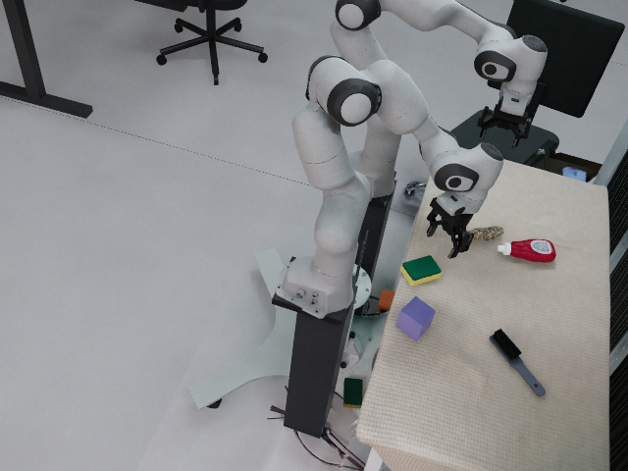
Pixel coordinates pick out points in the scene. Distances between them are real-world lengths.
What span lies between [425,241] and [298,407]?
72.0 centimetres

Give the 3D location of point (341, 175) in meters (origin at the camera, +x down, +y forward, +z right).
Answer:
(-0.139, 1.539, 0.065)

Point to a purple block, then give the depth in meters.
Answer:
(417,319), 1.799 meters

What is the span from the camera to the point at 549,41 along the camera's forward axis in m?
2.748

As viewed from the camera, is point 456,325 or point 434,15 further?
point 456,325

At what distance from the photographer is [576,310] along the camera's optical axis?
1971mm

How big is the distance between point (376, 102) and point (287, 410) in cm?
129.3

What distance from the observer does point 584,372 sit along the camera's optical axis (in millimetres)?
1825

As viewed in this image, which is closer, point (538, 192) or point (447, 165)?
point (447, 165)

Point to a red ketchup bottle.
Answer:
[544,250]

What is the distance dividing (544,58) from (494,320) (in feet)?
2.403

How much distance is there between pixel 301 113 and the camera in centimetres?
147.4

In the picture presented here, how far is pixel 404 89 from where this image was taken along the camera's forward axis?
1.467 m

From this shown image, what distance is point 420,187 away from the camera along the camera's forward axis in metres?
3.235

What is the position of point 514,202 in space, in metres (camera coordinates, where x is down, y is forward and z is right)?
(-0.112, 2.267, 0.682)

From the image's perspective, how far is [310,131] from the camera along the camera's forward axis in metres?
1.459

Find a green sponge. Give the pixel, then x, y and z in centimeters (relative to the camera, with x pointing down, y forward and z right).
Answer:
(349, 401), at (58.8, 235.8, 12.7)

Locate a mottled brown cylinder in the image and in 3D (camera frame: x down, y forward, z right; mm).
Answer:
(483, 235), at (-2, 2097, 532)

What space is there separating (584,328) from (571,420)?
317 mm

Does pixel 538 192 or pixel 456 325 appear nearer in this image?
pixel 456 325

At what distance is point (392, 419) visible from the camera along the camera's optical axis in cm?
167.7
